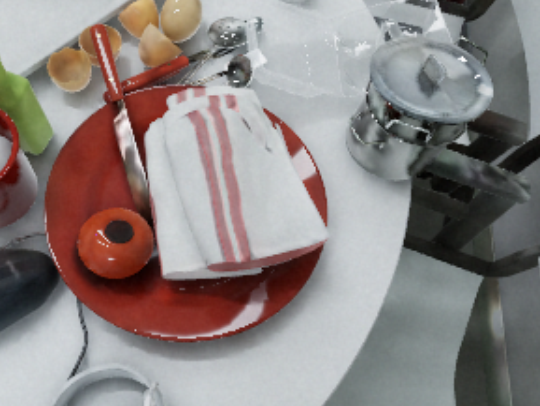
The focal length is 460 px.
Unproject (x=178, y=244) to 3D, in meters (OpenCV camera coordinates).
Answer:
(-0.077, 0.035, 0.378)

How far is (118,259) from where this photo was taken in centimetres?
35.2

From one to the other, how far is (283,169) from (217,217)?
7.6cm

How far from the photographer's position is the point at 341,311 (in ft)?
1.387

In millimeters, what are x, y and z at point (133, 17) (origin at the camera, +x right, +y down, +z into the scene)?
(-147, -198, 485)

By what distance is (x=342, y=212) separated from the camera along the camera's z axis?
46.6cm

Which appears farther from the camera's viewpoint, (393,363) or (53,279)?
(393,363)

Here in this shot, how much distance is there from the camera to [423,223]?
4.382 ft

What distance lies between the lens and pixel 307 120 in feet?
1.663

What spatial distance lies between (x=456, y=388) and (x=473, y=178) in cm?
67.3

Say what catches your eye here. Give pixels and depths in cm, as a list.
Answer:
- striped towel [219,146]: 37.5 cm
- skimmer [213,34]: 53.0 cm

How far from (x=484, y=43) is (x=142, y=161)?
52.15 inches

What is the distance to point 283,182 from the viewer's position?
15.44 inches

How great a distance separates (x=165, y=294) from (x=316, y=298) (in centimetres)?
13.5

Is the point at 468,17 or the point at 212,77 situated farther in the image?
the point at 468,17

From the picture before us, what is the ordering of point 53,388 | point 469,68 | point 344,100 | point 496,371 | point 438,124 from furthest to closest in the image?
1. point 496,371
2. point 344,100
3. point 469,68
4. point 438,124
5. point 53,388

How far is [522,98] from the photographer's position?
125.2cm

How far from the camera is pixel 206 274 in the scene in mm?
384
